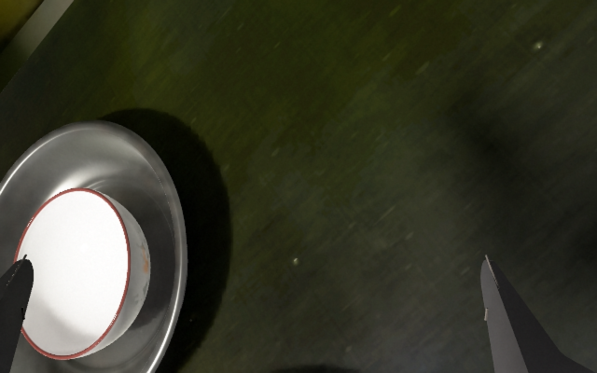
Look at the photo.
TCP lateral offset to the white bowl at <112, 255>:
94 millimetres to the left
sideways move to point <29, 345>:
149 millimetres to the left
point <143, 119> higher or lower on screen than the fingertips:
higher
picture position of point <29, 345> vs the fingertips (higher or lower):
lower
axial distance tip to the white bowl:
139 millimetres
